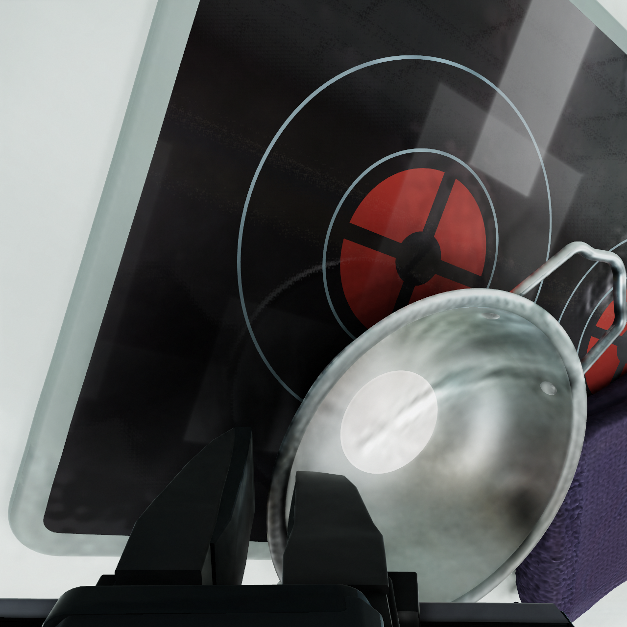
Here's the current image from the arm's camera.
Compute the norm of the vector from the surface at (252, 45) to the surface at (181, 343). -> 7.1 cm
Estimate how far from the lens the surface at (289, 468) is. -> 9.2 cm
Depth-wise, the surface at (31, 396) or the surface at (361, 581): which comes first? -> The surface at (361, 581)
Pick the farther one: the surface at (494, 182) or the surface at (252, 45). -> The surface at (494, 182)
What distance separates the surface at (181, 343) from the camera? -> 10.7 cm
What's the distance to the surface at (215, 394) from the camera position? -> 11.4 cm
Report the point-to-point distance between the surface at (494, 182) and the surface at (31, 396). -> 13.9 cm
